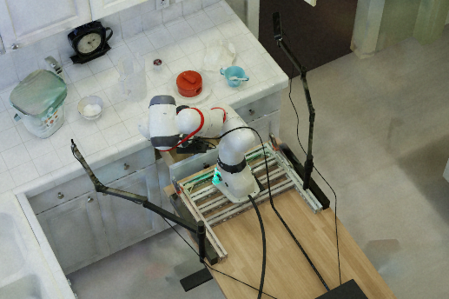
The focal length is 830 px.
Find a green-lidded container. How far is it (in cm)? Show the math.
Position in the image: (44, 117)
Edge pixels: (24, 125), (60, 77)
Apparent size = sqrt((60 - 24)^2 + (125 - 77)^2) = 60 px
Actual size: about 26.8 cm
Depth = focal length * actual size / apparent size = 830 * 26.8 / 60 = 370.7 cm
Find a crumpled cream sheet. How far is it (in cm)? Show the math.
Position in the image: (225, 54)
Edge pixels: (205, 52), (233, 59)
Apparent size = sqrt((233 - 205)^2 + (59 - 52)^2) = 29 px
Actual size: about 14.3 cm
Depth = focal length * actual size / apparent size = 830 * 14.3 / 29 = 409.3 cm
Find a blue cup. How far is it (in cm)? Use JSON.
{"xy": [227, 72], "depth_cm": 389.1}
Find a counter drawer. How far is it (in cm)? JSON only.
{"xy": [254, 112], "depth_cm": 394.9}
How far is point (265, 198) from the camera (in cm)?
359.6
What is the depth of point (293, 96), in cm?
504.5
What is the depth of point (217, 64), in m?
3.962
